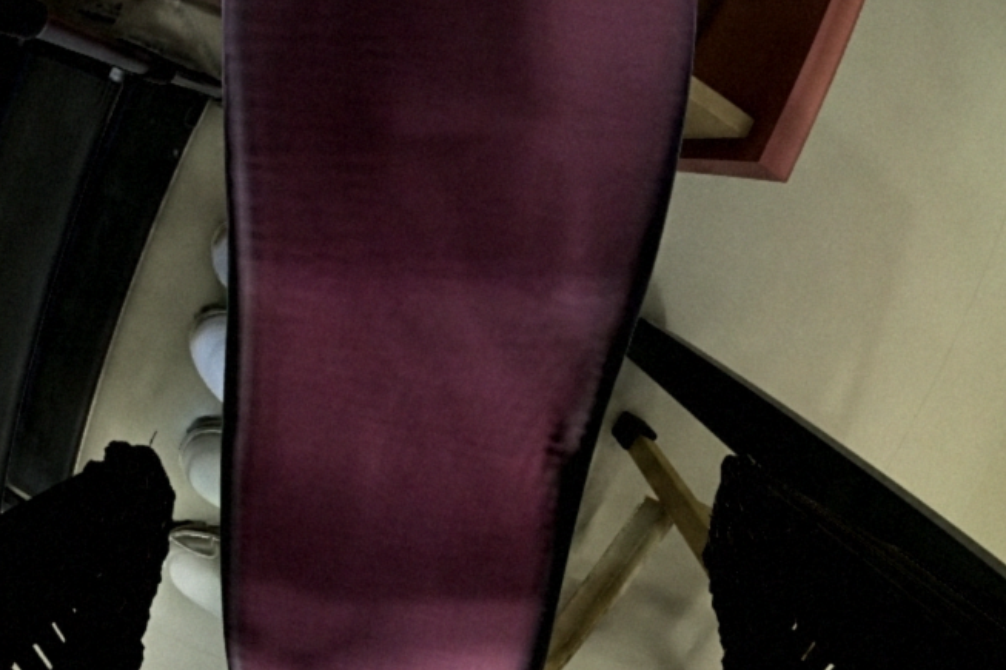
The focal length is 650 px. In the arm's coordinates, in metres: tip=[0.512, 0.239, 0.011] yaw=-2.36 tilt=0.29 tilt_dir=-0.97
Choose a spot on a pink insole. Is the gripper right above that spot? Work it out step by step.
Pink insole: pixel (421, 17)
Going straight down, the gripper lands at: (435, 467)
Error right in the picture: about -0.003 m
Error up in the picture: about 0.074 m
Picture right, in the arm's axes = (cos(yaw), sin(yaw)) = (cos(-2.36), sin(-2.36)) = (-0.710, -0.704)
Picture up, in the arm's axes = (-sin(yaw), cos(yaw)) = (0.704, -0.710)
Move = error right * picture right + error up * picture up = -0.003 * (-0.710, -0.704) + 0.074 * (0.704, -0.710) = (0.054, -0.050) m
New position = tip + move = (0.512, 0.239) + (0.054, -0.050) = (0.566, 0.189) m
Distance to move = sqrt(0.054^2 + (-0.050)^2) = 0.074 m
Lined up (within 0.02 m)? 0.074 >= 0.02, so no
